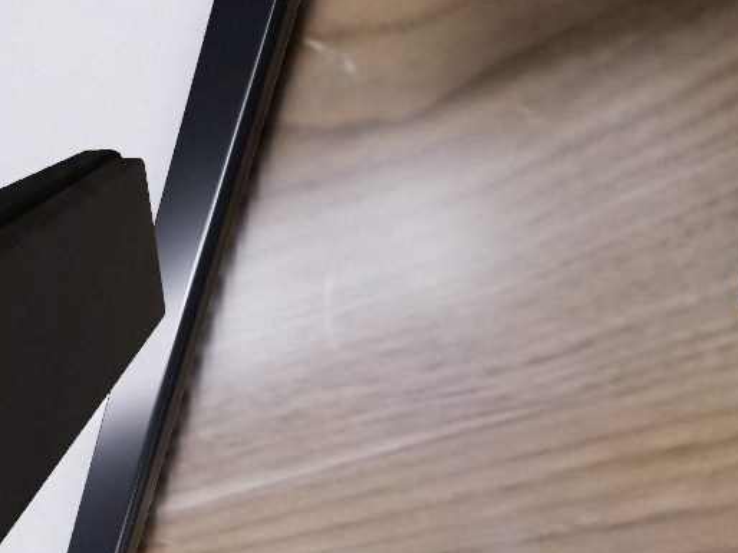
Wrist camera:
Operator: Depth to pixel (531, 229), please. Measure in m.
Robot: 0.169 m.
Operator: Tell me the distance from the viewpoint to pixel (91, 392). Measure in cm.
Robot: 7.6 cm.
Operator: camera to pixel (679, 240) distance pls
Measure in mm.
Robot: 162 mm.
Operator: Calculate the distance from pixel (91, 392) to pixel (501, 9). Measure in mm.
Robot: 119 mm.
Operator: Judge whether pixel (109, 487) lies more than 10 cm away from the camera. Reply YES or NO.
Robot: YES.
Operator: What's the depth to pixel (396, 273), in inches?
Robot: 7.0 in.
